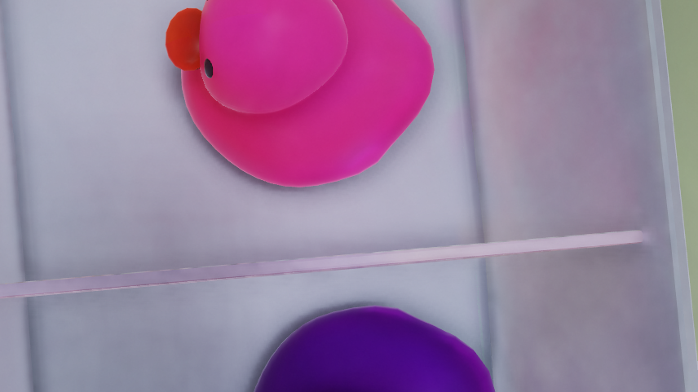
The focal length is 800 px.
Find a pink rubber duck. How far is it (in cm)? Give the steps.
Pixel: (302, 116)
Edge pixels: (182, 83), (431, 83)
Apparent span = 431 − 182 = 249 px
Actual span ≈ 5.2 cm
Depth = focal length × actual span / apparent span = 800 × 5.2 / 249 = 16.7 cm
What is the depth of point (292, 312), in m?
0.185
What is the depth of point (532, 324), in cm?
16.4
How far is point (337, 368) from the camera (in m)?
0.162
